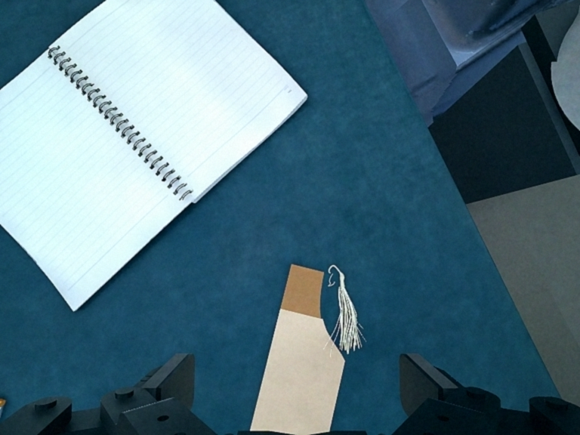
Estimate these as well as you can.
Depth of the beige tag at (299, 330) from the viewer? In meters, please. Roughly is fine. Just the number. 0.31
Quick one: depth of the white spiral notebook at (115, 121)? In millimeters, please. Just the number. 322
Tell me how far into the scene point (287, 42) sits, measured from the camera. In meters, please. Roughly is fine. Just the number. 0.34
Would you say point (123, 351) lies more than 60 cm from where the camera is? Nope.
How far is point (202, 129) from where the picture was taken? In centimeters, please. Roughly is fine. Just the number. 32
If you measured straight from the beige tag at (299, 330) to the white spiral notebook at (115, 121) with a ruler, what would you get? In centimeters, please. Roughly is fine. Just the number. 26
